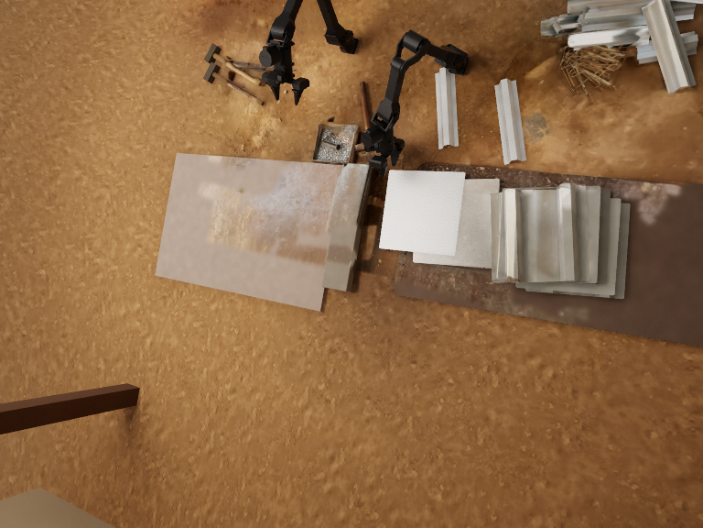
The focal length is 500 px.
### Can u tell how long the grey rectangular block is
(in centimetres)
Approx. 52 cm

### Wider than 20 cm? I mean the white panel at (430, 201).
Yes

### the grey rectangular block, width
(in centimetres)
Approx. 12 cm

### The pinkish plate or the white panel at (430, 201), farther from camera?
The pinkish plate

